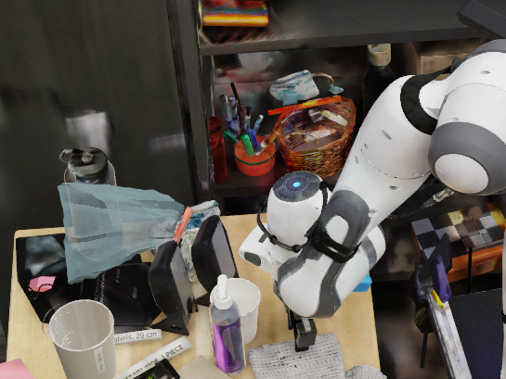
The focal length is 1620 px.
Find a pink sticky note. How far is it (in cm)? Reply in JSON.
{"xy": [18, 376], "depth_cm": 255.4}
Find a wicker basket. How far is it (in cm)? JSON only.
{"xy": [304, 142], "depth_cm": 318.4}
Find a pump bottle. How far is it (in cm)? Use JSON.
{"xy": [227, 354], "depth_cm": 249.8}
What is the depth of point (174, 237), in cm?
257.8
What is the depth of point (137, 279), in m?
2.638
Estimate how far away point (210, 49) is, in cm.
285.3
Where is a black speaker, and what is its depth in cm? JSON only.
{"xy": [179, 311], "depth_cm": 254.7}
